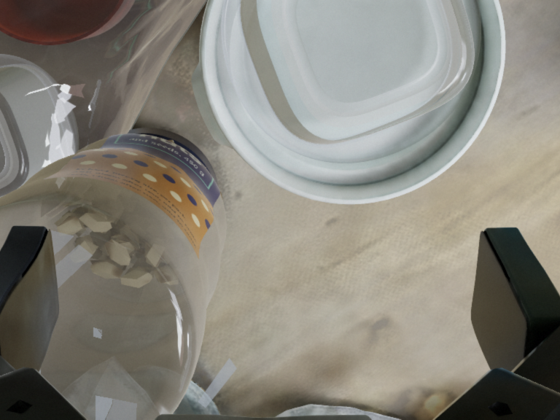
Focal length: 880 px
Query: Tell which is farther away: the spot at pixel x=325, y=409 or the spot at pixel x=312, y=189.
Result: I think the spot at pixel x=325, y=409.
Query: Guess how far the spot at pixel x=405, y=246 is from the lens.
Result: Roughly 440 mm.
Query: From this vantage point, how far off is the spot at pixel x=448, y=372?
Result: Looks like 454 mm.
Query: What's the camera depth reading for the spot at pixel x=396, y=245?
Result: It's roughly 440 mm from the lens.
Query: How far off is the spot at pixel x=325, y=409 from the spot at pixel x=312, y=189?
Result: Close to 200 mm.
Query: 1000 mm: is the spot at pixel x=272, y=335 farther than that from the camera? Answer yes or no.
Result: No.
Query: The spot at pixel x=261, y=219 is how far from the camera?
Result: Approximately 437 mm.
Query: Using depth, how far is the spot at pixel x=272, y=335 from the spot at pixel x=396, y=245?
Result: Roughly 78 mm in a straight line.
